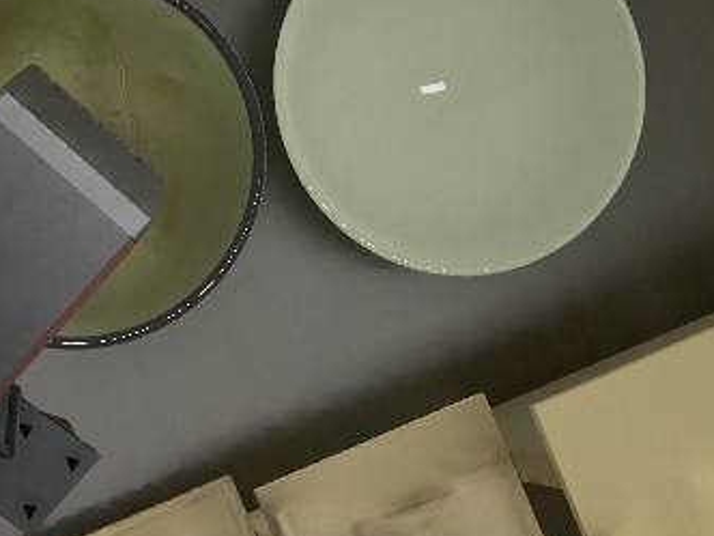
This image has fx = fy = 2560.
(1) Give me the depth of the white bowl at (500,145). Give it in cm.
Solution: 81.7
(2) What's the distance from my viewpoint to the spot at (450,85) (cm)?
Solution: 82.2
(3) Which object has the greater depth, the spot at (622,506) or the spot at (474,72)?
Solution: spot at (474,72)
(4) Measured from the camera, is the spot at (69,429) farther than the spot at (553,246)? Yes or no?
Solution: No.
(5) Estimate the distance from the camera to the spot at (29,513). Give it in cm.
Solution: 63.1
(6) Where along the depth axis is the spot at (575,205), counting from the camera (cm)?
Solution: 78.6
